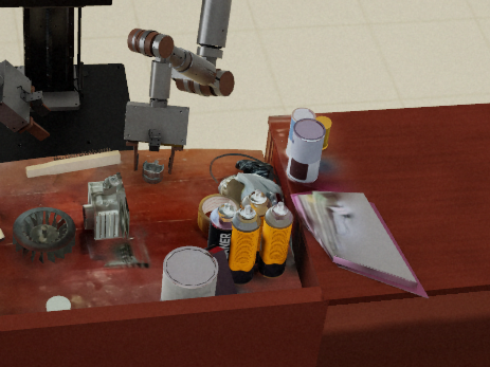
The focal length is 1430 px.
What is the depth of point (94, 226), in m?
3.165
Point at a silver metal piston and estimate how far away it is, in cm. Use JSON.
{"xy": [157, 172], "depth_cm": 334.3}
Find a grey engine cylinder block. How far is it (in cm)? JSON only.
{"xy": [114, 219], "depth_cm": 315.0}
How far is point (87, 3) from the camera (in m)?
3.650
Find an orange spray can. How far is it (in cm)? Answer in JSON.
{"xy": [275, 231], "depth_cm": 309.3}
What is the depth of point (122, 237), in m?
3.225
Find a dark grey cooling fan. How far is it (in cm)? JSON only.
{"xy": [25, 234], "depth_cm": 314.4}
